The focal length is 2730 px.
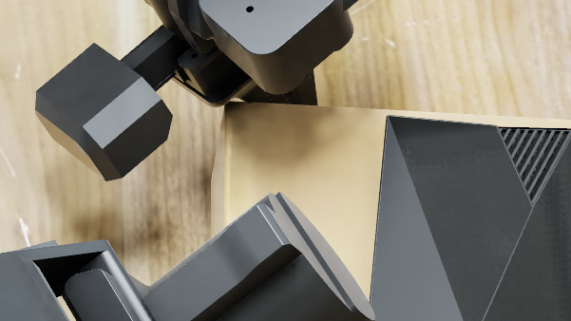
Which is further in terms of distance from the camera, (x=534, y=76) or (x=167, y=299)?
(x=534, y=76)

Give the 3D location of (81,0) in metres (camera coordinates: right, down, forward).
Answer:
(-0.098, -0.077, 1.310)

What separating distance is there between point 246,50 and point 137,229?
0.480 feet

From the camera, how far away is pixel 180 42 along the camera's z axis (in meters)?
1.181

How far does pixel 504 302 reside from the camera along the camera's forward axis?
1105mm

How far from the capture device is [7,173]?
123.9 centimetres

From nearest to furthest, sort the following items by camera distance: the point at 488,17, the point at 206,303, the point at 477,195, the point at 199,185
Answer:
the point at 206,303
the point at 477,195
the point at 199,185
the point at 488,17

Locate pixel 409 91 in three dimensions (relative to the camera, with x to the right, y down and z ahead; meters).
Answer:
(0.059, -0.033, 1.296)

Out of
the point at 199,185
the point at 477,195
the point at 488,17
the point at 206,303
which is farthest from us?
the point at 488,17

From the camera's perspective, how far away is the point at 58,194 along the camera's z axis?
123.5 cm

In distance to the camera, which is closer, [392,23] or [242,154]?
[242,154]

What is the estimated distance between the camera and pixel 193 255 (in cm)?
93.9

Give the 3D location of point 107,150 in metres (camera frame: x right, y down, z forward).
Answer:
(-0.075, -0.004, 1.150)

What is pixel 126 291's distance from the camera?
924mm

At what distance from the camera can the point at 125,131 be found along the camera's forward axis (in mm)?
1152

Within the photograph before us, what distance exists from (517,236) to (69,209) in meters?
0.218

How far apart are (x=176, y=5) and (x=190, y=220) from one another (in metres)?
0.130

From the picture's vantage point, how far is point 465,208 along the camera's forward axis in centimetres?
114.0

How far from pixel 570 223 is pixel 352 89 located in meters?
0.189

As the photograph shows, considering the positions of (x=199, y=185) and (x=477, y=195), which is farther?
(x=199, y=185)

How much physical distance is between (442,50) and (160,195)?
16.6 cm

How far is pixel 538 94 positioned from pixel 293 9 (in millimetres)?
223

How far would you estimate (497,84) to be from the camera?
130.5cm
